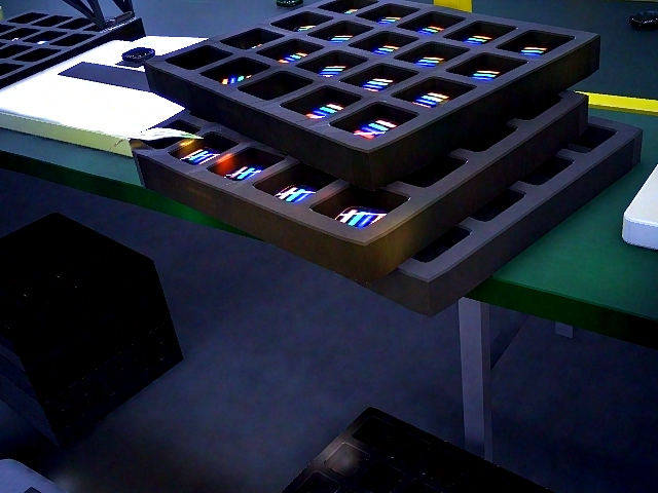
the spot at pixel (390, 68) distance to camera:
81.1 centimeters.
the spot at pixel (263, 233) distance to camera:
68.0 centimeters.
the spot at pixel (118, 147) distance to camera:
98.3 centimeters.
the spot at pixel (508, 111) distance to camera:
73.3 centimeters.
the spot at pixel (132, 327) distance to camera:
167.9 centimeters.
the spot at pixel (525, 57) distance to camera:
77.3 centimeters.
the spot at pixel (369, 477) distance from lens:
132.8 centimeters.
